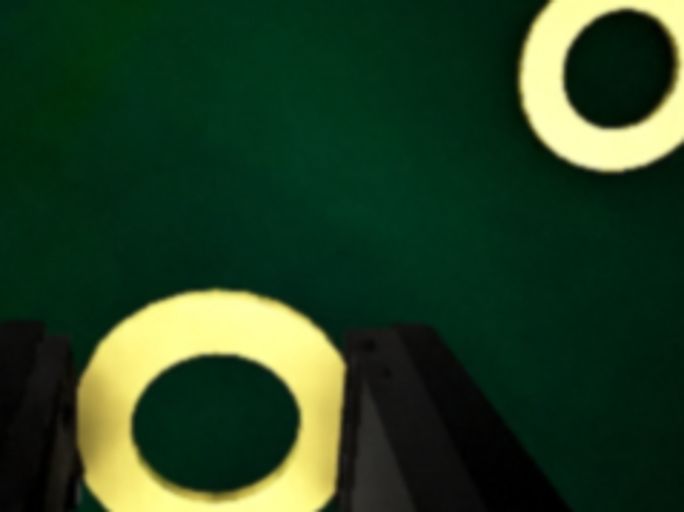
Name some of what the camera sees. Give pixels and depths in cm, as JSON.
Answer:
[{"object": "pale yellow ring", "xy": [267, 330], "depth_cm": 6.9}]

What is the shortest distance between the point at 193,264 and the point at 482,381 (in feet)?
0.133

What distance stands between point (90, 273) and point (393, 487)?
0.207 feet

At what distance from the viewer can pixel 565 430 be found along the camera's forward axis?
0.402ft

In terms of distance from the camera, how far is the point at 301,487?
0.075 meters

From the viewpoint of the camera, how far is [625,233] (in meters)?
0.117

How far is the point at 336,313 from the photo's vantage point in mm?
113

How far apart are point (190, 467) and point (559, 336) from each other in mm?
51

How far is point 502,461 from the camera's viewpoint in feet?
0.183

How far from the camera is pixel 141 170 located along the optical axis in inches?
4.13

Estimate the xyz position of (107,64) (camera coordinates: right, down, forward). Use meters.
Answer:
(-0.027, -0.022, 0.101)

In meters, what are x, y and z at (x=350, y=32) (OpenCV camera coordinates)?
(0.001, -0.026, 0.106)

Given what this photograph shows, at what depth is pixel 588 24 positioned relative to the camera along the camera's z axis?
0.362 ft

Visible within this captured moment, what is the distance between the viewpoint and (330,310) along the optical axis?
0.113 meters
